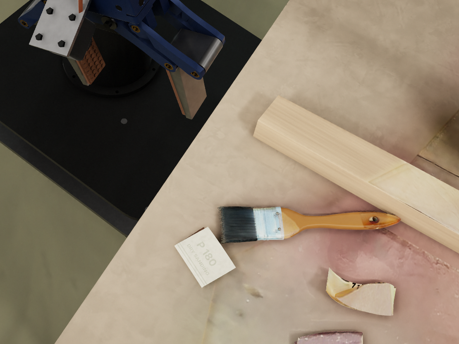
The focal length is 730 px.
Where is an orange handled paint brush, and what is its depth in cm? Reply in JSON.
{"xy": [284, 218], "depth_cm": 80.3}
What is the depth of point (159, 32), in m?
1.52
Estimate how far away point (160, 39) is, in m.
0.42
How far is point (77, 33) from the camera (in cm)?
40.4
